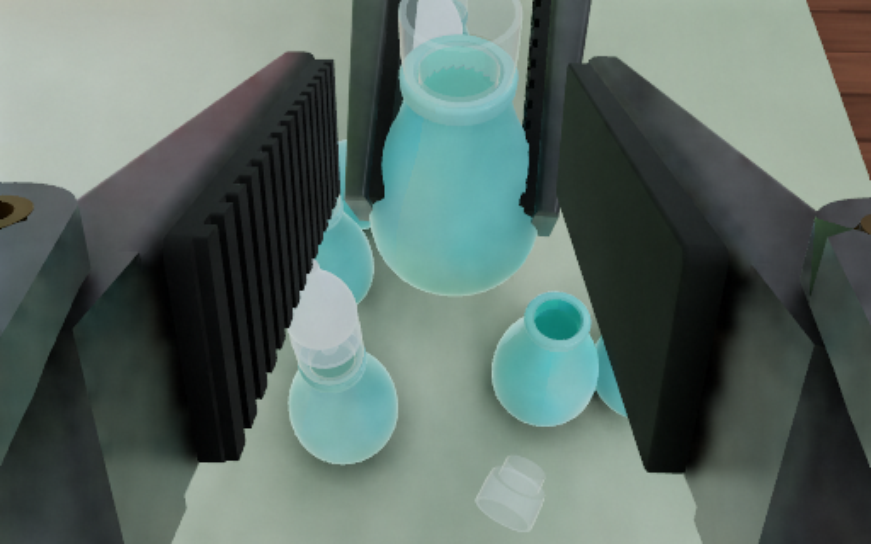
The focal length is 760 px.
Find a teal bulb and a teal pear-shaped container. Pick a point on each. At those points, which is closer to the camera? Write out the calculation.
Teal bulb: at (473, 216), depth ≈ 14.1 cm
Teal pear-shaped container: at (552, 378), depth ≈ 24.2 cm
Comparison: 14.1 < 24.2
Closer to the camera: teal bulb
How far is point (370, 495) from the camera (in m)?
0.258
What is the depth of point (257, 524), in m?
0.252
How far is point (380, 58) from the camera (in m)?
0.149
